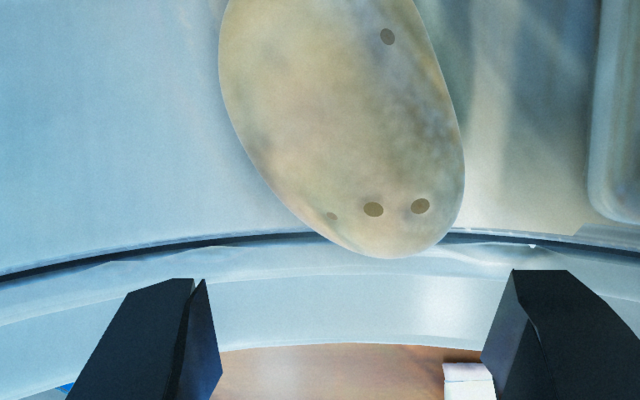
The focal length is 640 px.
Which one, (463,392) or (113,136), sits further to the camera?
(463,392)

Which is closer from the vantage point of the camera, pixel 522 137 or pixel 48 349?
pixel 522 137

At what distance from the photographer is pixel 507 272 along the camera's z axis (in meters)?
0.146

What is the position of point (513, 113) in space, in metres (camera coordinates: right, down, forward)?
(0.041, -0.018, 0.135)

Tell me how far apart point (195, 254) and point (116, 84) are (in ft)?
0.138

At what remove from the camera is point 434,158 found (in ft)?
0.372

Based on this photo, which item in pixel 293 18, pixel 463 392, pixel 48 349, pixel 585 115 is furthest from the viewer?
pixel 463 392

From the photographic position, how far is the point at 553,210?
138mm

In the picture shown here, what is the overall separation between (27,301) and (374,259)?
7.7cm

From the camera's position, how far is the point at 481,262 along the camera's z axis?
14.7 centimetres

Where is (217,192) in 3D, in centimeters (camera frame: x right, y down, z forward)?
(-2.3, -0.2, 14.5)

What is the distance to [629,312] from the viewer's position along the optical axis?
0.492 ft

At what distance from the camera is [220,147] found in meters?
0.142

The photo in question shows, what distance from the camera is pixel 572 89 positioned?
0.425 feet

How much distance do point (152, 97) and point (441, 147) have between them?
6.2cm

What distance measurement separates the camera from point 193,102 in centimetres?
13.8
